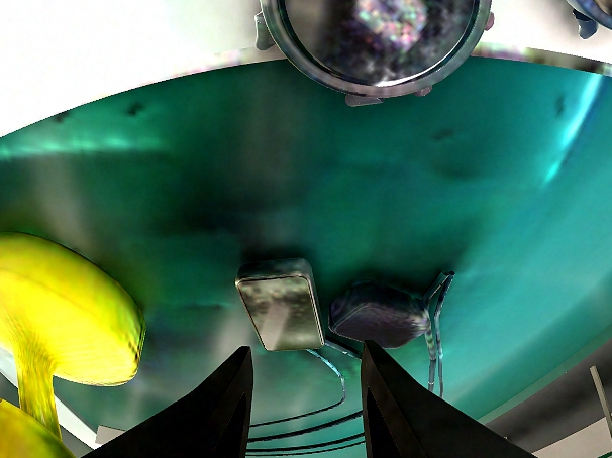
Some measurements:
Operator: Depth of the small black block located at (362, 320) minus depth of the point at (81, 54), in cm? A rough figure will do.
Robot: Approximately 6 centimeters
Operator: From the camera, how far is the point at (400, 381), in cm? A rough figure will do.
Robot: Approximately 8 centimeters
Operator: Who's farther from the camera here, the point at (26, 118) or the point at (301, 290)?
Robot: The point at (301, 290)
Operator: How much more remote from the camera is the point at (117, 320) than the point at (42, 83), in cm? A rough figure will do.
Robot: Approximately 5 centimeters
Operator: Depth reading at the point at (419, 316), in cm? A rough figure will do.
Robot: Approximately 13 centimeters
